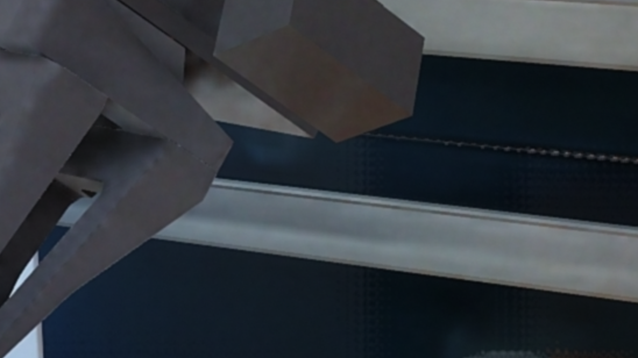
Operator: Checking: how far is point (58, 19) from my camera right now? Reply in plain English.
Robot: The camera is separated from point (58, 19) by 0.599 metres.
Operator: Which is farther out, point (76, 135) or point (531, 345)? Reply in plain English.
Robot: Between point (76, 135) and point (531, 345), the more distant from the lens is point (531, 345).
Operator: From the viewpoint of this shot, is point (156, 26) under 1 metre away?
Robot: yep
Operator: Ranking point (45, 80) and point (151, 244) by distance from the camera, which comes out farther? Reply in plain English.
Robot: When point (45, 80) and point (151, 244) are compared by camera distance, the farther is point (151, 244).
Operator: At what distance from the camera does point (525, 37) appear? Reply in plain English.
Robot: The photo places point (525, 37) at a depth of 1.658 metres.
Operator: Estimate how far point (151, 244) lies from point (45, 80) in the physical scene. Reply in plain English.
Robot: Straight-line distance, point (45, 80) to point (151, 244): 1.278 metres.
